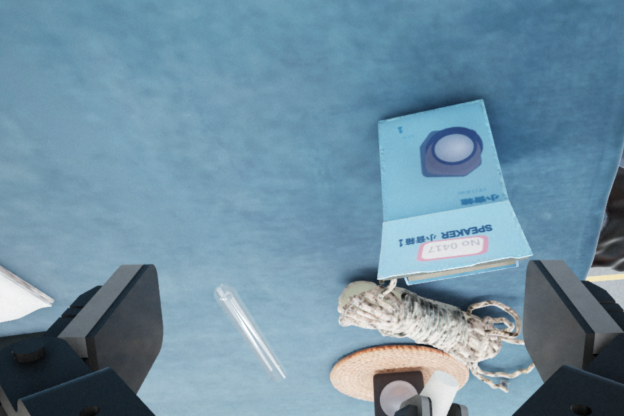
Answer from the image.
By how much should the gripper move forward to bring its tips level with the surface at x=201, y=219 (centimeters)? 33.4
Find the gripper displacement, left-right and up-down in the camera view, that aligns it with the surface at x=603, y=21. Give it in centimeters. Count right and up as positive. [14.2, 5.8]
Where is the blue box near x=445, y=147 left-right relative to the gripper fingers, and how far (centimeters)? Count right as positive. 6.0
you're the gripper. is the surface at x=235, y=248 less than 68 cm from your fingertips? (yes/no) Yes.
Does the end effector need a leftward or rightward shift to align with the surface at x=201, y=219? left
What forward advance puts the fingertips level with the blue box near x=445, y=147 (centimeters)? 23.6
Can you tell how far the surface at x=603, y=21 is from the camera (centimeters)? 35.4
